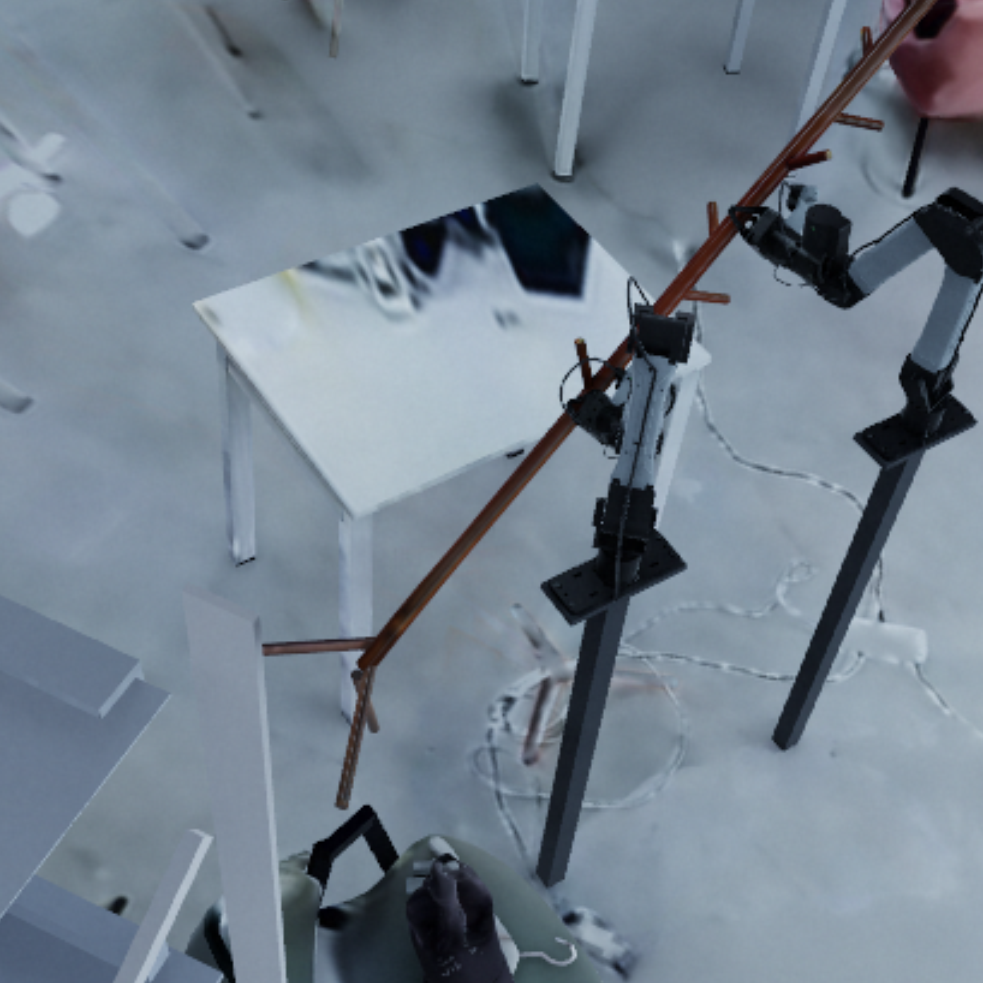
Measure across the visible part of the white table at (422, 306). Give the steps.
Actual size ~ 100.4 cm
Edge pixels: (226, 532), (529, 185)
Size in the image = sqrt((529 - 226)**2 + (532 - 185)**2) = 461 px
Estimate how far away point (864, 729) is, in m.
3.220
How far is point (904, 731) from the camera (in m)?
3.229
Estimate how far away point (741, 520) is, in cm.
357.1
